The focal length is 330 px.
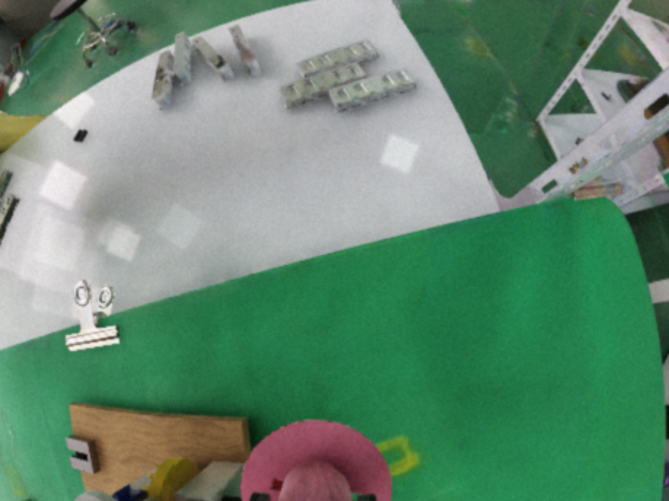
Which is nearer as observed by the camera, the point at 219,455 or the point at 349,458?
the point at 349,458

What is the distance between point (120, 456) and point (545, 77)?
197.6 centimetres

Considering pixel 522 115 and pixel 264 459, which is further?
pixel 522 115

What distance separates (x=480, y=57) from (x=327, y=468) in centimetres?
173.6

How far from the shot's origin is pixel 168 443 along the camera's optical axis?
0.666 feet

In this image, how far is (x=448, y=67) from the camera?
1.289 metres

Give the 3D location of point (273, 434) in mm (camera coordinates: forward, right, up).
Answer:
(128, -27, -82)

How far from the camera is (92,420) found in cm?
21.0

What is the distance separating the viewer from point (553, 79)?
1277mm

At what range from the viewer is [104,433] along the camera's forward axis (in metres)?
0.206

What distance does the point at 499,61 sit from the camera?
1301mm

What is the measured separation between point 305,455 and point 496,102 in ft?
4.999

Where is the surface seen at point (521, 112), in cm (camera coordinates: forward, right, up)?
(121.9, 82.7, 63.1)

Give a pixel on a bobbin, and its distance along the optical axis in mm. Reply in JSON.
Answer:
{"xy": [314, 492], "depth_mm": 82}

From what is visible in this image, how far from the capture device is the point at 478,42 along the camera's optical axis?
1.336m

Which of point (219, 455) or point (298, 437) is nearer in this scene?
point (298, 437)

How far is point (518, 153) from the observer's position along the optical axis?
1.167 m

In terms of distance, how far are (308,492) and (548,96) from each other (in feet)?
5.828

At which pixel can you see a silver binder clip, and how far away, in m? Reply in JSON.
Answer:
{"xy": [95, 337], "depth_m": 0.239}
